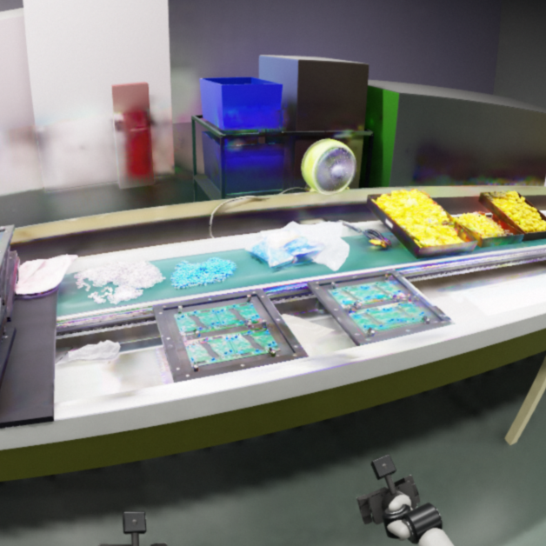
Query: I'd like to know the distance between the conveyor workbench @ (63, 427) and the black board @ (38, 348).
Result: It comes to 199 mm.
Query: Checking: how far is the black board @ (38, 348) from my camera right now?
Result: Estimated at 811 mm.
Query: How far from the camera would you say the conveyor workbench @ (63, 427) is?
Result: 687 mm, roughly.
Query: Quick one: the surface at (325, 265) nearer the lens than the surface at (137, 304)?
Result: No.
Query: From the surface at (137, 304), how far is the surface at (392, 196)?
Result: Estimated: 856 mm.
Query: Any idea how far the surface at (325, 265) is from the surface at (90, 316)?
Result: 600 mm
Query: How far away does the surface at (347, 152) sit from the point where this was shot?
Result: Somewhere near 1507 mm.
Query: For this image, determine the depth of the surface at (392, 196).
Result: Approximately 1416 mm.
